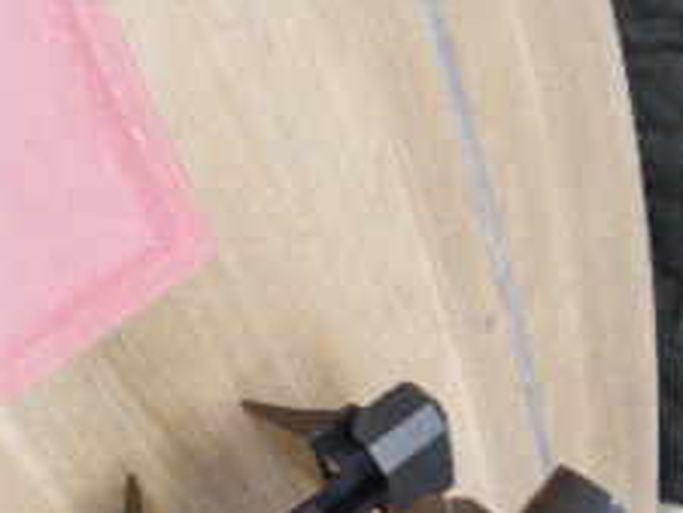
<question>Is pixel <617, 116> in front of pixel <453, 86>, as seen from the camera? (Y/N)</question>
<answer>N</answer>
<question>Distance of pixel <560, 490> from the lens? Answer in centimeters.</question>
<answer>17.1 centimeters</answer>
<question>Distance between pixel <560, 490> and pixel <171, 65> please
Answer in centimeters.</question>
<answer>26.4 centimeters</answer>
